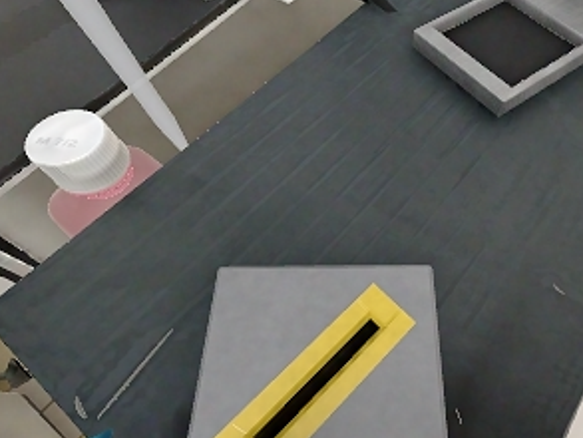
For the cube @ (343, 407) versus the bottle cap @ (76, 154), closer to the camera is the cube.
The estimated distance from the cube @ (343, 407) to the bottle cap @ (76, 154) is 19.4 cm.
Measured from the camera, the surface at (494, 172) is 21.5 cm away.
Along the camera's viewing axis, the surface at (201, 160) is 25.6 cm out.
